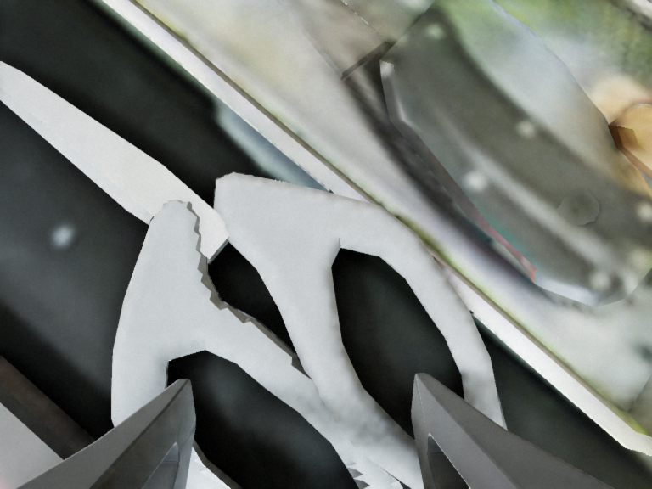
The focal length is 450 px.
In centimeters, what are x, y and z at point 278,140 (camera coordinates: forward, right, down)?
(13.7, -1.5, -3.1)

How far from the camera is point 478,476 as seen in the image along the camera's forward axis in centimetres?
7.4

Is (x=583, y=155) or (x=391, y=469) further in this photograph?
(x=583, y=155)

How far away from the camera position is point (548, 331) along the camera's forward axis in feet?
0.45

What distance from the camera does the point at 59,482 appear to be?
64 mm

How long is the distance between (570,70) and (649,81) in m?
0.03

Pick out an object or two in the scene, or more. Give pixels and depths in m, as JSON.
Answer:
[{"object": "dark grey handle", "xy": [514, 139], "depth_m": 0.149}, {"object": "scissors", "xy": [296, 227], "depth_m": 0.125}]

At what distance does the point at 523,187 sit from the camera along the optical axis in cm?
14.8

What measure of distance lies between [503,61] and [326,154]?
71 millimetres

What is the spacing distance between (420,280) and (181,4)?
12.4 cm

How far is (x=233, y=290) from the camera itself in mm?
136

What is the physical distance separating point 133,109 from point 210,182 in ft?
0.12

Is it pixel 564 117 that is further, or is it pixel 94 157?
pixel 564 117

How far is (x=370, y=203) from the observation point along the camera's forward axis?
13.1 centimetres

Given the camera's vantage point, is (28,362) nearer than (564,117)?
Yes

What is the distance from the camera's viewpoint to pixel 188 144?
147 mm

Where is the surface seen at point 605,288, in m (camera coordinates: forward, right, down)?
(0.140, 0.087, 0.014)

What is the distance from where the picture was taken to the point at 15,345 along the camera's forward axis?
0.418ft
